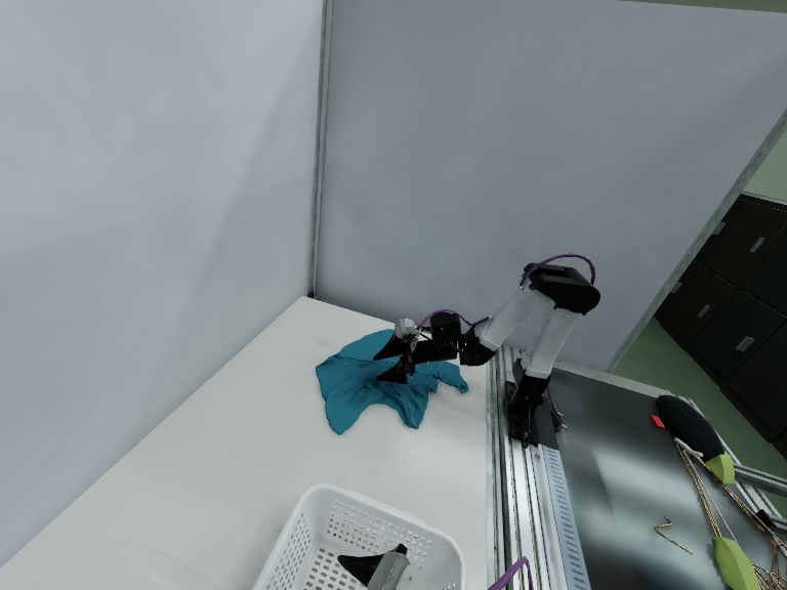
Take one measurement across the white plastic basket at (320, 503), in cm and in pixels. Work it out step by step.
Physical size ≈ 25.4 cm
Opposite edges: (278, 536), (450, 536)
Size in pixels = 450 − 278 = 172 px
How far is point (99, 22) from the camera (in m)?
0.394
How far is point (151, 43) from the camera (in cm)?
45.7
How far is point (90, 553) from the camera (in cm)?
48.6
